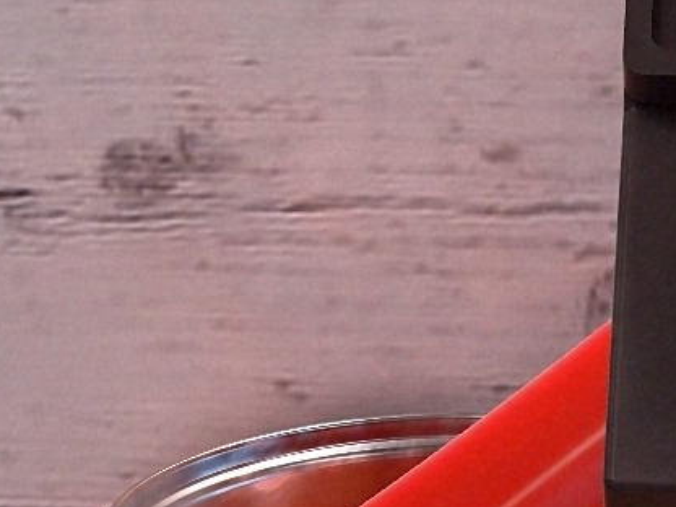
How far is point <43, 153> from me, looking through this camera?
26.4 inches.
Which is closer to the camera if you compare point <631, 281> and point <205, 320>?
Point <631, 281>.
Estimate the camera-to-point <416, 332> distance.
26.3 inches.
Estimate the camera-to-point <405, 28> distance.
25.8 inches.
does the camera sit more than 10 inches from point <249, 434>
Yep.
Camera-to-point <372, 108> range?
25.9 inches.
